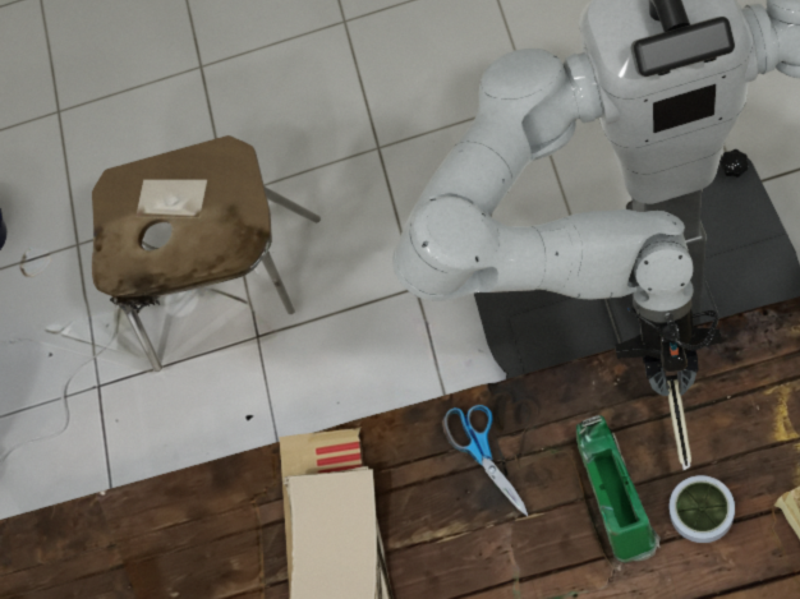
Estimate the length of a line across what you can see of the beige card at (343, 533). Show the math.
Real size ≈ 13.3 cm
Edge pixels: (292, 534), (376, 533)
Size in the image = √((376 − 292)² + (534 − 533)²) = 84 px
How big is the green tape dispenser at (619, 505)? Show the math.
Real size ≈ 23.0 cm
Edge pixels: (582, 421), (643, 560)
Size in the image = √((643 − 582)² + (560 − 421)²) = 152 px
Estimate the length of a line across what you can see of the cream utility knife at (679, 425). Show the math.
Real size ≈ 14.0 cm
Edge pixels: (671, 375), (686, 468)
Size in the image = √((686 − 671)² + (468 − 375)²) = 94 px
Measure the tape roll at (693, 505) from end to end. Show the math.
Real size ≈ 10.1 cm
Edge pixels: (702, 475), (702, 542)
Size in the image = 542 − 475 = 67 px
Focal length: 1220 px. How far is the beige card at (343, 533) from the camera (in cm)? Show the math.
Distance = focal length × real size / size in the image = 1220 × 13.3 / 84 = 193.2 cm
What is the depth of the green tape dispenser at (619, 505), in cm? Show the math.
Distance = focal length × real size / size in the image = 1220 × 23.0 / 152 = 184.6 cm
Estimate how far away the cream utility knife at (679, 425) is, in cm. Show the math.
Distance = focal length × real size / size in the image = 1220 × 14.0 / 94 = 181.7 cm
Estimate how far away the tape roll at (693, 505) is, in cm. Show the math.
Distance = focal length × real size / size in the image = 1220 × 10.1 / 67 = 183.9 cm
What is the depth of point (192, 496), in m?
1.980
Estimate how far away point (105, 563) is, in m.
1.956
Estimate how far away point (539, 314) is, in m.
2.764
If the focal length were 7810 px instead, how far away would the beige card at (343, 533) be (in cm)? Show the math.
Distance = focal length × real size / size in the image = 7810 × 13.3 / 84 = 1236.6 cm
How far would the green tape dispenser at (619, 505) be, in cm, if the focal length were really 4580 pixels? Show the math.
Distance = focal length × real size / size in the image = 4580 × 23.0 / 152 = 693.0 cm
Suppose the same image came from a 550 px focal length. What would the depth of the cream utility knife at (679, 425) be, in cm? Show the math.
Distance = focal length × real size / size in the image = 550 × 14.0 / 94 = 81.9 cm
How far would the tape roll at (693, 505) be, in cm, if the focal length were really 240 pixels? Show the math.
Distance = focal length × real size / size in the image = 240 × 10.1 / 67 = 36.2 cm
